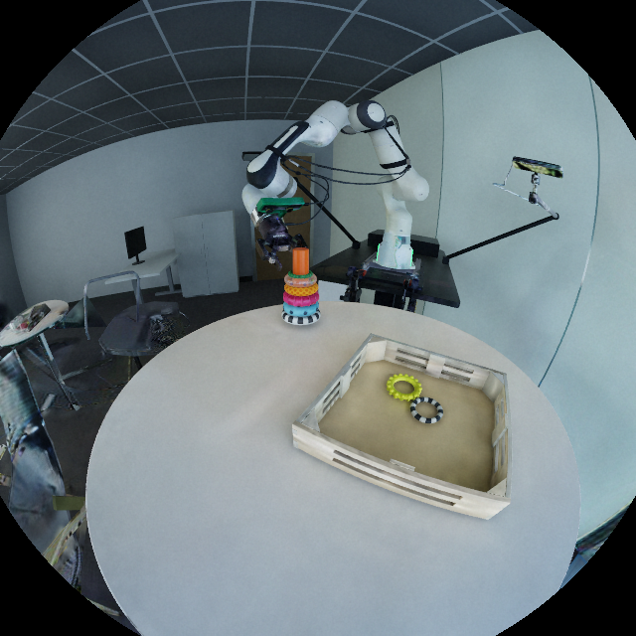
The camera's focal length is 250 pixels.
The depth at the orange cylinder at [303, 259] is 59.9 centimetres.
The range from the camera to the wooden tray at [426, 465] is 28.9 centimetres.
Given the yellow-green ring at [399, 397] and the chair at [133, 325], the farther one from the lens is the chair.
From where the picture was taken, point [519, 462] is about 26.2 centimetres away.
Between point [305, 371] and point [223, 532], the lens is nearest to point [223, 532].
